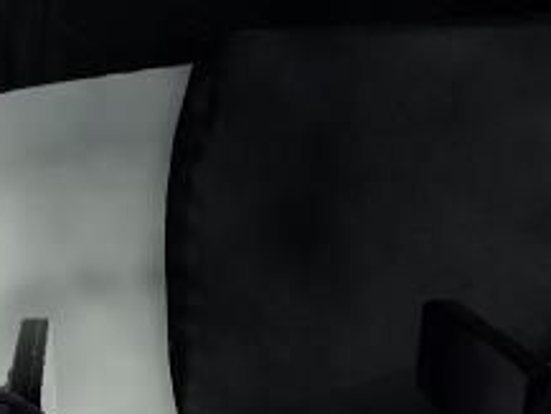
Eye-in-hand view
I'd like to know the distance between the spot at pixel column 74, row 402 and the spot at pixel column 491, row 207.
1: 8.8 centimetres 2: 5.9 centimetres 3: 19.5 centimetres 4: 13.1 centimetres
4

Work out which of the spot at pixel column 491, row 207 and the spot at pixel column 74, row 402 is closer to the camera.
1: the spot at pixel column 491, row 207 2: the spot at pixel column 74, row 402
2

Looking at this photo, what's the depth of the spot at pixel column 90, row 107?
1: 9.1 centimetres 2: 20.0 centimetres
2

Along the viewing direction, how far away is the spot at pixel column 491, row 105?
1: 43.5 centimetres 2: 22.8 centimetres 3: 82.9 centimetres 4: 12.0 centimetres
2

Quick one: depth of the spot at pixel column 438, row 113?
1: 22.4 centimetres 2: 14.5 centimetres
1

